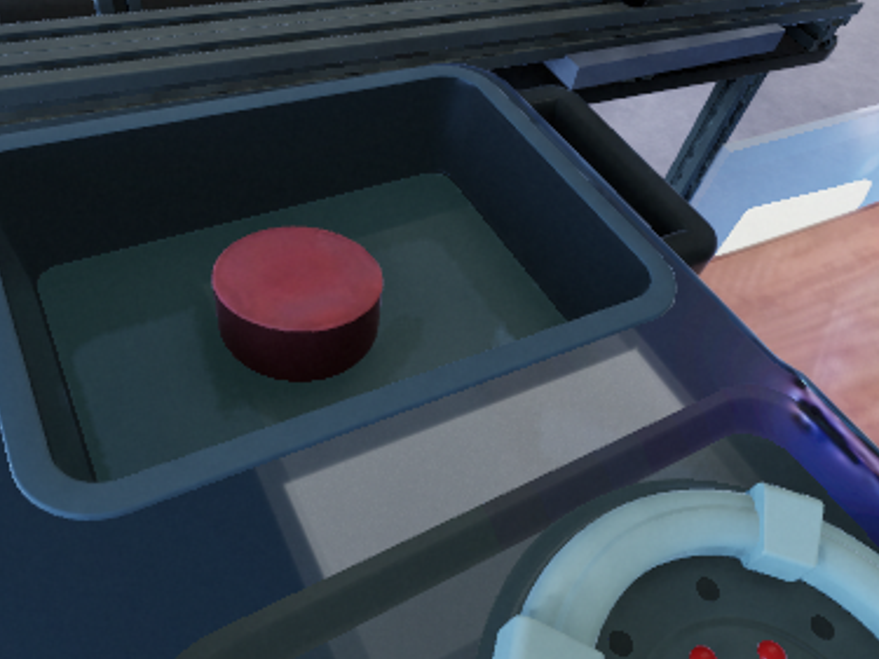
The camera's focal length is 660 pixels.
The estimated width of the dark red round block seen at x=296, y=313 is 3.8 cm.
